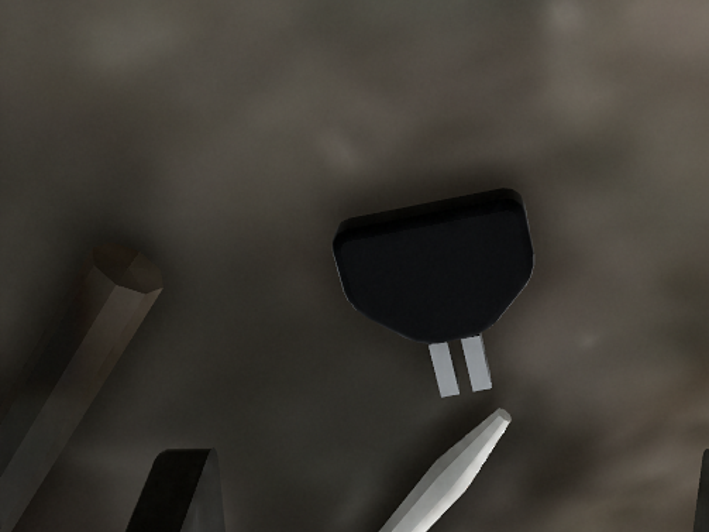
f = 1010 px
> How would you describe where the punch is, relative to the fingers, on all three gripper axes? Reply in plain English.
12 millimeters to the left, 66 millimeters down and 75 millimeters forward, relative to the hand.
> Relative to my fingertips, how far to the side is the spot at pixel (x=83, y=387)? Tell me briefly.
Best guess: 77 millimeters to the left.
> How much must you move, and which ways, to put your fingers on the spot at pixel (x=448, y=230)? Tell me briefly.
1 millimeter to the left, 7 millimeters up and 73 millimeters forward.
> how much to nudge the hand left or right for the dark metal bar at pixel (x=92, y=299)
Tell me briefly.
Best guess: 72 millimeters to the left.
> How far apart are the jaw tips and the black rounded block? Tell me briefly.
74 millimeters.
